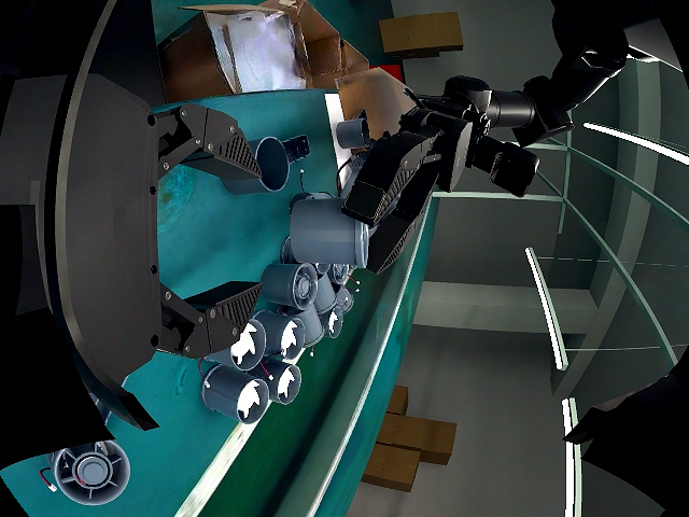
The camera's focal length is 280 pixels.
[request] Work out how far the gray housing at column 356, row 127 is from the camera's viewpoint. Tell me briefly.
[reply] I'd estimate 508 mm.
[request] Straight-line distance, point column 145, row 204 to the gray housing at column 356, row 127? Tell me briefly.
[reply] ~508 mm
[request] What's the camera depth reading for the gray cylinder at column 335, row 245? Tell me briefly.
[reply] That's 205 mm.
[request] depth from camera for point column 145, row 204
Tell me briefly.
[reply] I'd say 68 mm.
[request] Give me the range from the camera to point column 264, row 427. Tell me briefly.
[reply] Around 367 mm.
